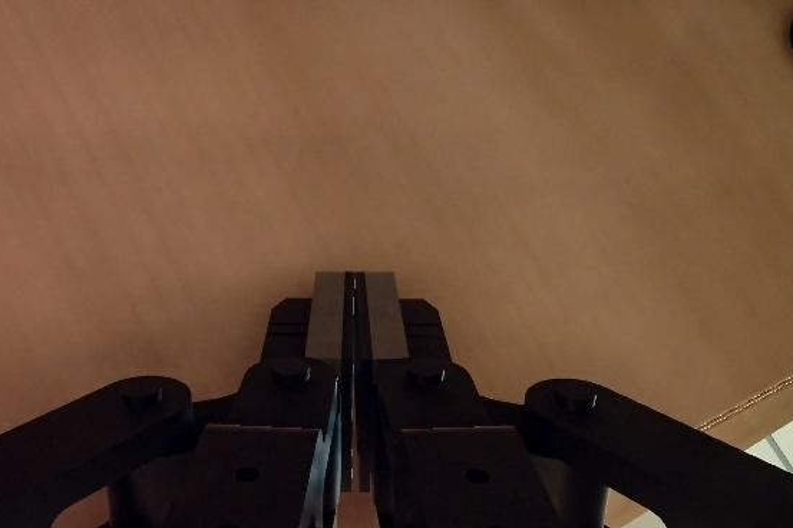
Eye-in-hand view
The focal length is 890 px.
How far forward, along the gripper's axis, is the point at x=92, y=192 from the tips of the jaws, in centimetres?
3.2 cm
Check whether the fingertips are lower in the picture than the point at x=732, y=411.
No
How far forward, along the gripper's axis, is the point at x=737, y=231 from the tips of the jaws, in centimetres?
3.8 cm
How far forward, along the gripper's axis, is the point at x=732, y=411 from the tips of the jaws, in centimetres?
1.0 cm
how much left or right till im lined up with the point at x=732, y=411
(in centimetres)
7.3 cm to the right
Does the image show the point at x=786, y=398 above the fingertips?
No
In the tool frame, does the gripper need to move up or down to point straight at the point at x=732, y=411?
Down
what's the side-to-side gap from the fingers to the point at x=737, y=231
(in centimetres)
8.0 cm to the right
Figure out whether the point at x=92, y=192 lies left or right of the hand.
Left
